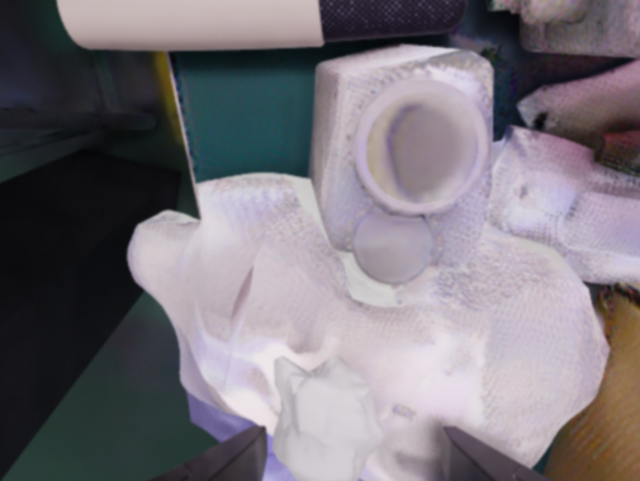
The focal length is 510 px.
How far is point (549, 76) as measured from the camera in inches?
8.24

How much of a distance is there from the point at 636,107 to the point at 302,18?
0.468ft

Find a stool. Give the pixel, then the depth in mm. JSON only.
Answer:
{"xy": [12, 118], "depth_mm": 520}

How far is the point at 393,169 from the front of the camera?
0.147 meters

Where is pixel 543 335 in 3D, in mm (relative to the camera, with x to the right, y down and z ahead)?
(74, 32, 162)

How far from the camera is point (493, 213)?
0.726 ft

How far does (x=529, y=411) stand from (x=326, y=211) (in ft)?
0.311

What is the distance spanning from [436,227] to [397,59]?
0.053 metres

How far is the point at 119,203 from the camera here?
1.966 ft

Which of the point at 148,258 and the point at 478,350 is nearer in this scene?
the point at 478,350

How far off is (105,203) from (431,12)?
50.2 cm

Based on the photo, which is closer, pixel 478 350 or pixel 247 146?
pixel 478 350

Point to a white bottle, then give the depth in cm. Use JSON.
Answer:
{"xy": [397, 159], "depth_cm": 14.6}

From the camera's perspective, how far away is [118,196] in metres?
0.620

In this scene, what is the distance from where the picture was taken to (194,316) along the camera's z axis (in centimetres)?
19.1

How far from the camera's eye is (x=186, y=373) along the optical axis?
0.241 metres

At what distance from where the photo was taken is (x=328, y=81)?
17.4cm

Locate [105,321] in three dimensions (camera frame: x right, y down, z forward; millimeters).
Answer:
(-232, 89, 571)

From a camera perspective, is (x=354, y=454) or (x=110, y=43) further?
(x=110, y=43)
